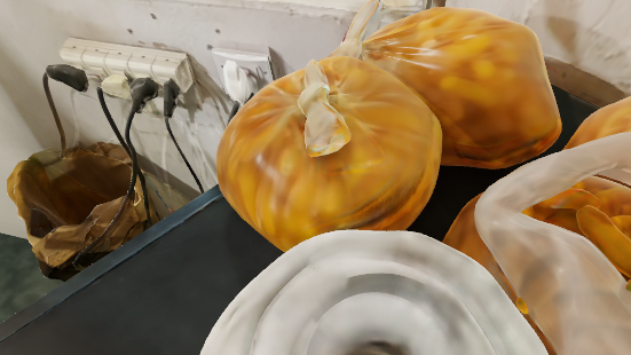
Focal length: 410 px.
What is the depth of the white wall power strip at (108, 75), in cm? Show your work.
True size ≈ 23.0 cm
Edge pixels: (47, 67), (188, 87)
Apparent size = sqrt((188 - 47)^2 + (87 - 67)^2) = 142 px
Distance from the camera = focal length * true size / apparent size = 410 * 23.0 / 142 = 66.4 cm
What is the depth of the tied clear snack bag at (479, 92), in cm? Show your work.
True size ≈ 17.0 cm
Edge pixels: (369, 0), (547, 148)
Apparent size = sqrt((547 - 369)^2 + (148 - 0)^2) = 231 px
Distance from the camera = focal length * true size / apparent size = 410 * 17.0 / 231 = 30.2 cm
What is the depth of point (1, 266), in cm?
151.4
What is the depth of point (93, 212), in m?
0.828
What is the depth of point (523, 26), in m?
0.314
